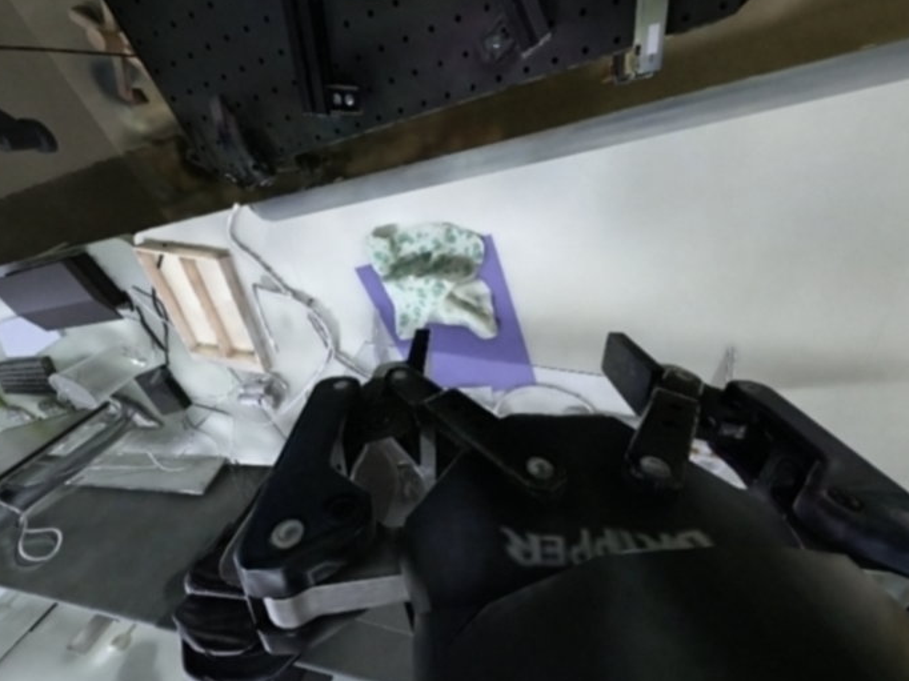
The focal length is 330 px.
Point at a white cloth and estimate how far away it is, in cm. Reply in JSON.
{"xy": [443, 255], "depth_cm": 53.3}
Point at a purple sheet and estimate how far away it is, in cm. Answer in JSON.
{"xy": [507, 344], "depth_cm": 61.4}
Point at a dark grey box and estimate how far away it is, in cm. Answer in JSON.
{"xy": [61, 297], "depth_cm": 71.7}
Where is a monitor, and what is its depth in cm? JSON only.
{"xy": [39, 436], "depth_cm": 83.3}
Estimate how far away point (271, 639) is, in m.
0.062
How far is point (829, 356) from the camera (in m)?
0.507
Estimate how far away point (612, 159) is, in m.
0.421
